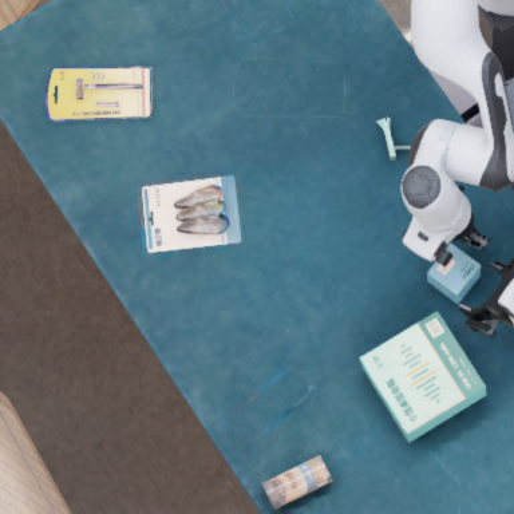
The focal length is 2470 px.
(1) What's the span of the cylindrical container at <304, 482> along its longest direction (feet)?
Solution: 0.3 ft
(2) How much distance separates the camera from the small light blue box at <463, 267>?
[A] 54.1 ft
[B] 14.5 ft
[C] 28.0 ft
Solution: B
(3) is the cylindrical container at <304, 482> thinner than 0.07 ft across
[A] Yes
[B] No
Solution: B
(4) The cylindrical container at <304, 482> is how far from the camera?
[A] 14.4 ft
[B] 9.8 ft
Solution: A
